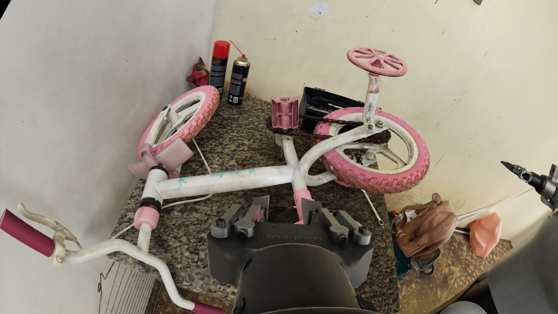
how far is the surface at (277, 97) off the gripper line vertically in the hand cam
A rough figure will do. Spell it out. Five inches up.
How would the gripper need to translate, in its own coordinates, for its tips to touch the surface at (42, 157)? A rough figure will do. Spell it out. Sixteen inches to the left, two inches up, one inch forward.
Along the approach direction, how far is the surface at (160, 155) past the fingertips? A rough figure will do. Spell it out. Eight inches.
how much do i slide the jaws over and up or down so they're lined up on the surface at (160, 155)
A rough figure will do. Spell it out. Ten inches to the left, one inch up.
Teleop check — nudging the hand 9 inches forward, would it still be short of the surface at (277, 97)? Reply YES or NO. NO.
